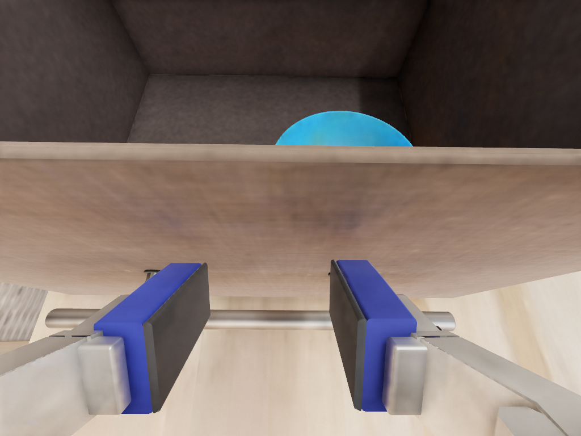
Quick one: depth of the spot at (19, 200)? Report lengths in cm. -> 6.4 cm.
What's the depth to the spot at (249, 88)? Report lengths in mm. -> 332 mm.
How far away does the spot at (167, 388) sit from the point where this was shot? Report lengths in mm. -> 57 mm.
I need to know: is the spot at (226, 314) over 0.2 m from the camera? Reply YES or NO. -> NO.
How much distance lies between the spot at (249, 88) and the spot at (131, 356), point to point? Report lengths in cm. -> 34.0 cm.
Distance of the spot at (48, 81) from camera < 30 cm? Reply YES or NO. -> YES.
